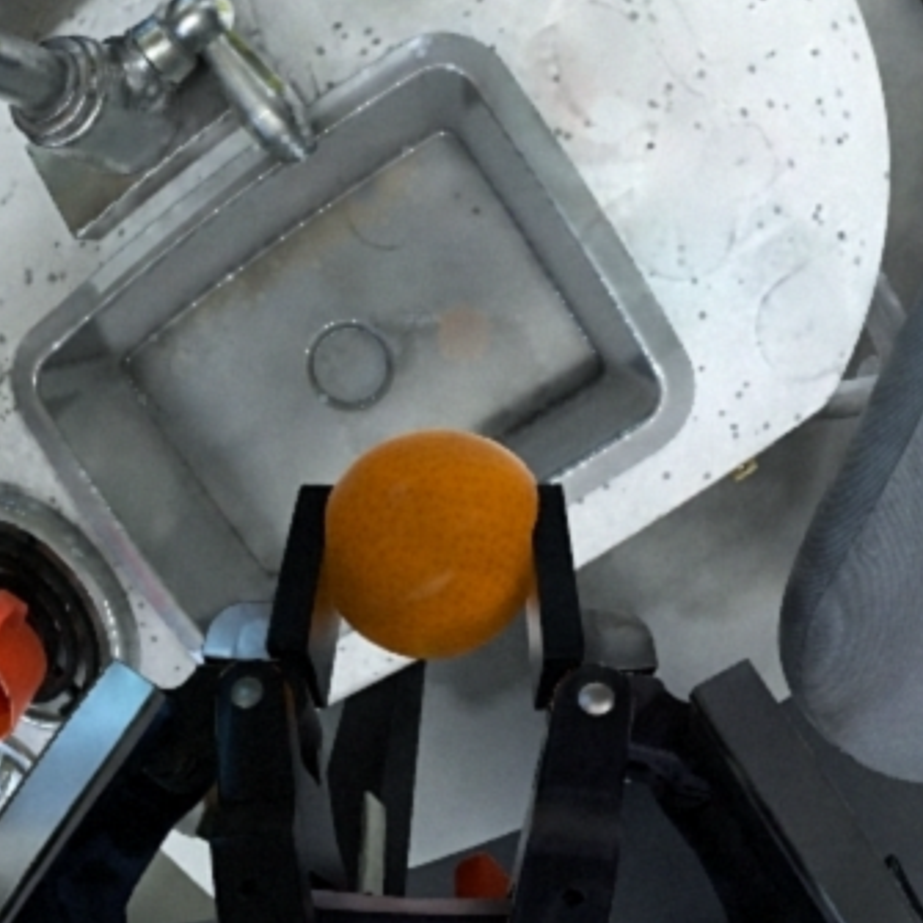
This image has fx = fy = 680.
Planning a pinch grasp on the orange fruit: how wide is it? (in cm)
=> approximately 3 centimetres
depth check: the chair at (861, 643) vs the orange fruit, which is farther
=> the chair
